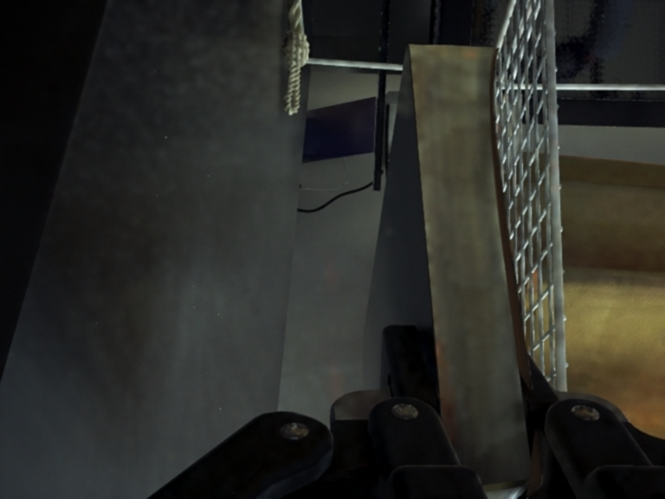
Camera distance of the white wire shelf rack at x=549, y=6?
49.9 cm

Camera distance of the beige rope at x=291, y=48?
61.0 cm

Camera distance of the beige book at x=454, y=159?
16.6 cm

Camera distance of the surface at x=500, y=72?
70.4 cm

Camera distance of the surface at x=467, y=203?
16.0 cm

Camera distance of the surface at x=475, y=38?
121.4 cm

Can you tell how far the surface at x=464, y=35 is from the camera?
120.7 cm

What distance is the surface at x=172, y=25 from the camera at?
28.1 cm

